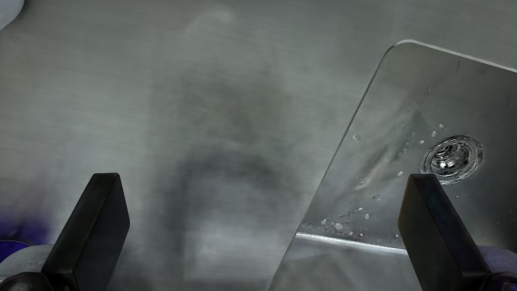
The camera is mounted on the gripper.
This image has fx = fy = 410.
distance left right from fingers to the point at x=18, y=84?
Left 0.253 m
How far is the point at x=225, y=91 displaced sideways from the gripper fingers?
Left 0.038 m
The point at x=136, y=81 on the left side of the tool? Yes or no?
Yes
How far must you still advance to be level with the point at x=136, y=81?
0.295 m
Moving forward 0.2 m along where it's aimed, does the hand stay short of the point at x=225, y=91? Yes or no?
Yes
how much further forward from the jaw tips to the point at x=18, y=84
0.285 m
